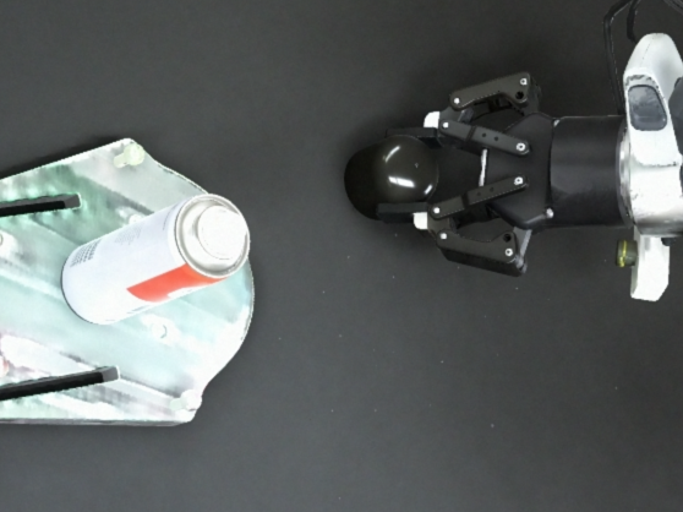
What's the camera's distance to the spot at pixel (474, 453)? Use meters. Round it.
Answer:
1.8 m
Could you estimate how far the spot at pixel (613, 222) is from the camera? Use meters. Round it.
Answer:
1.7 m
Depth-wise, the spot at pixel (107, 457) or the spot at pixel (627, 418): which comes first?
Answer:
the spot at pixel (107, 457)
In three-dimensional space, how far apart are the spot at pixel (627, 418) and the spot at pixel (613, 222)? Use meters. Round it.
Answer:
0.2 m
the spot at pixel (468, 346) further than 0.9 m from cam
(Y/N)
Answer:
Y
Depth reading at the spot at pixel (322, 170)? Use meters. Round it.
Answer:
1.7 m
